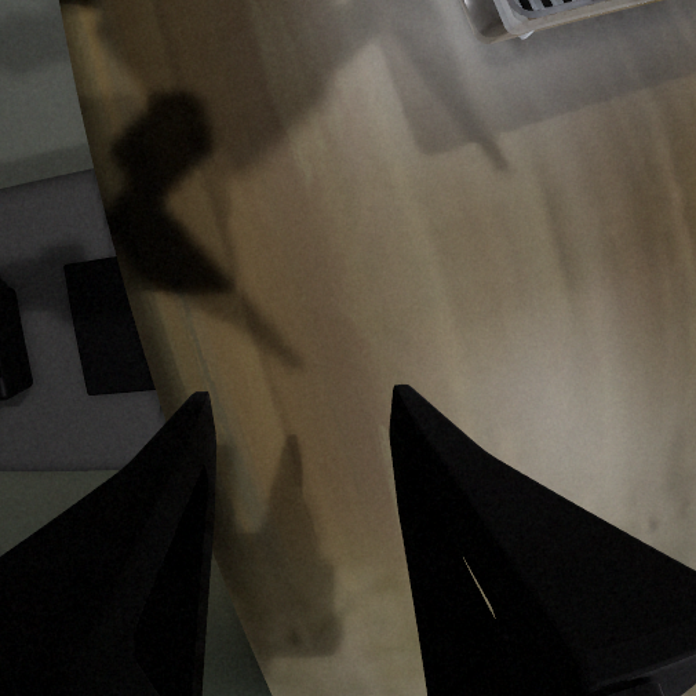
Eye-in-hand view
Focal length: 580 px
The spot at pixel 28,357 closer than the spot at pixel 443,685? True or false? false
Give me the direct distance from the spot at pixel 157,590 to the spot at pixel 443,685. Measure in centimeters. Roughly is fine. 5cm
In terms of distance to the camera, which is greater: the spot at pixel 83,374 or the spot at pixel 550,671? the spot at pixel 83,374
What's the range from the camera to the spot at pixel 22,341 (centimeters)? Roughly is fine. 78cm
Quick one: depth of the spot at pixel 157,590 (centimeters)? Roughly is fine. 9cm
